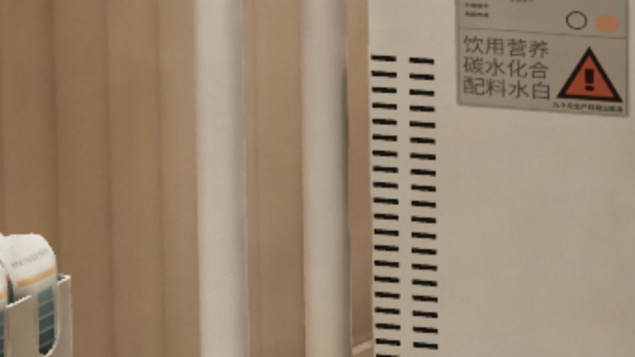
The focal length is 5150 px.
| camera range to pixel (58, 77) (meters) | 3.67 |
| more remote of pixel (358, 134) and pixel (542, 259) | pixel (358, 134) |
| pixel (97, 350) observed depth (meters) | 3.75 |
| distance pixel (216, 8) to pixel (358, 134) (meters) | 0.67 |
